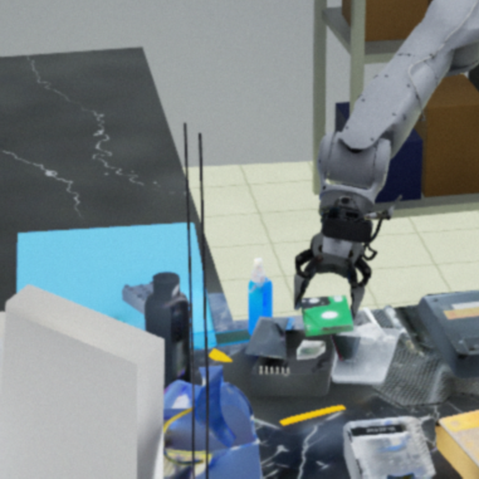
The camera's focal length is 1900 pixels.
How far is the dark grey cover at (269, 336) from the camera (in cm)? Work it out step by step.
Physical size ≈ 5.0 cm
Opposite edges: (251, 335), (285, 338)
Size in the image = √((285 - 251)² + (338 - 335)²) = 34 px
Distance from the camera = focal length · physical size / size in the image = 1900 · 5.0 / 34 = 279.4 cm
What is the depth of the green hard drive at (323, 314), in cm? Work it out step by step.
Physical size ≈ 7.0 cm
Opposite edges: (303, 317), (350, 312)
Size in the image = √((350 - 303)² + (317 - 312)²) = 47 px
Distance from the camera = focal length · physical size / size in the image = 1900 · 7.0 / 47 = 283.0 cm
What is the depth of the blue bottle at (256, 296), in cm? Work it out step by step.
Physical size ≈ 3.7 cm
Opposite edges: (247, 296), (272, 296)
Size in the image = 272 - 247 = 25 px
Distance from the camera = focal length · physical size / size in the image = 1900 · 3.7 / 25 = 281.2 cm
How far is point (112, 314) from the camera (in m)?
2.955
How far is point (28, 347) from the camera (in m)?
2.132
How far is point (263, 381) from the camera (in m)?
2.723
